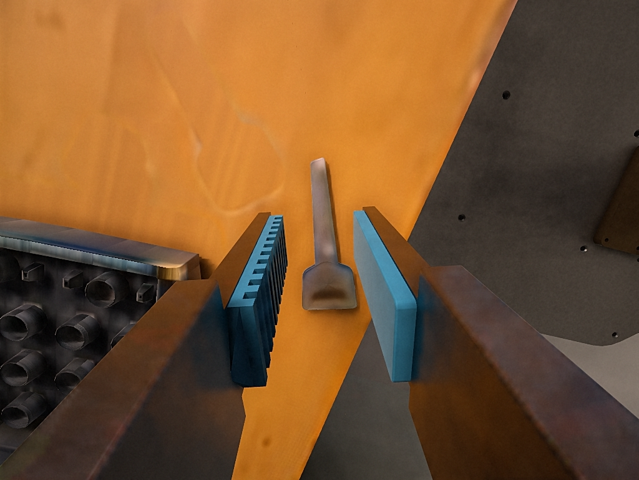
The photo places the surface at x=214, y=343 at a depth of 0.04 metres.
Seen from the camera, the surface at x=577, y=114 lies at a depth of 0.46 metres.
The surface at x=214, y=343 and the surface at x=577, y=114 are 0.63 metres apart.
From the look of it, the surface at x=564, y=30 is 0.43 metres from the camera.
